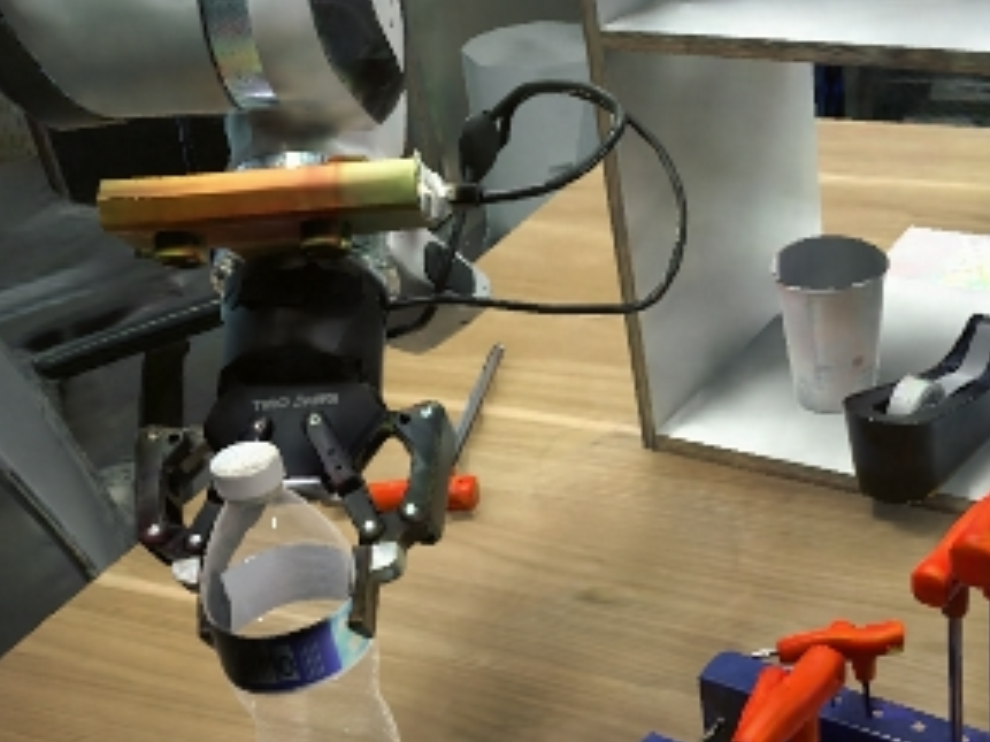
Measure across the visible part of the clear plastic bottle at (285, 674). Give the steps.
Actual size ≈ 6.3 cm
Endpoints: (231, 689), (379, 651)
Size in pixels = √((379 − 231)² + (689 − 651)²) = 153 px
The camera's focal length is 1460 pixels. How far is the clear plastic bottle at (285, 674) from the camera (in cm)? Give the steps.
Depth = focal length × actual size ÷ size in pixels = 1460 × 6.3 ÷ 153 = 60.1 cm
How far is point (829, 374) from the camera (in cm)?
105.3
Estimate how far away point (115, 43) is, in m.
0.626
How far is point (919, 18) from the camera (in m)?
0.868
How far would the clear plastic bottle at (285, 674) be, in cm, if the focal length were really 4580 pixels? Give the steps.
Depth = focal length × actual size ÷ size in pixels = 4580 × 6.3 ÷ 153 = 188.6 cm
